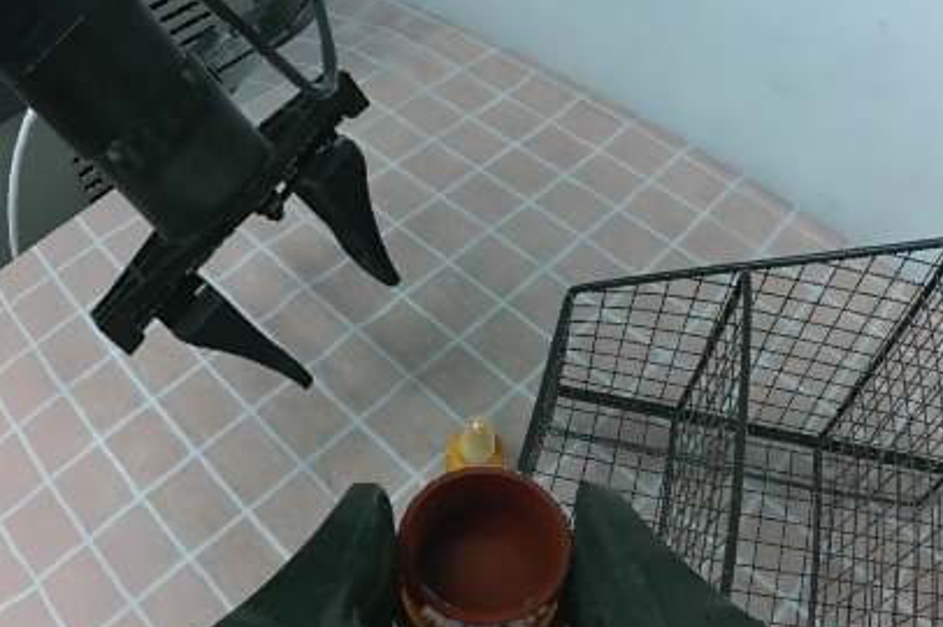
Q: How far do the fingertips need to slide left or right to match up with the black wire container at (837, 447)? Tell me briefly.
A: Roughly 0.185 meters to the right.
Q: What's the approach-axis offset to the black wire container at (837, 447) from the fingertips? Tell me briefly.
A: 0.220 meters or so.
